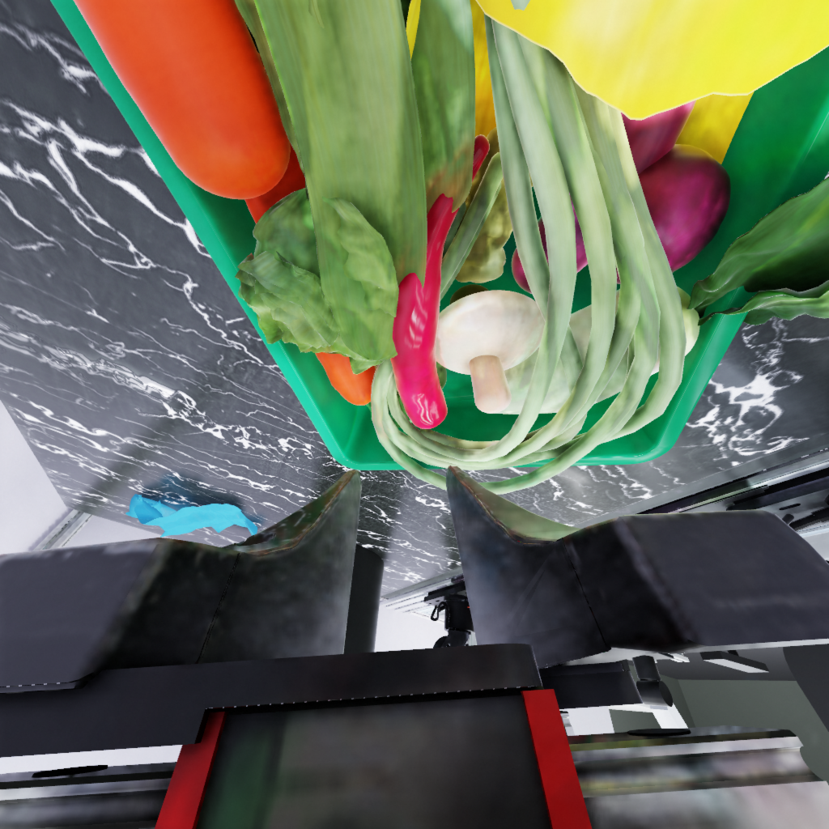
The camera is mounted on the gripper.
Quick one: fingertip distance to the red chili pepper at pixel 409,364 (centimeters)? Approximately 5.5 cm.
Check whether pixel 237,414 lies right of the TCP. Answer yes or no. No.
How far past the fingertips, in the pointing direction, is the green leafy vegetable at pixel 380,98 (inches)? Approximately 2.2 in.
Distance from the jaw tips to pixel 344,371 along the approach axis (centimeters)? Approximately 8.1 cm.
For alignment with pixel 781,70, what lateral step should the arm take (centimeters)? Right 7.9 cm.
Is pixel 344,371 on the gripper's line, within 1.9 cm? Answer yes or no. No.
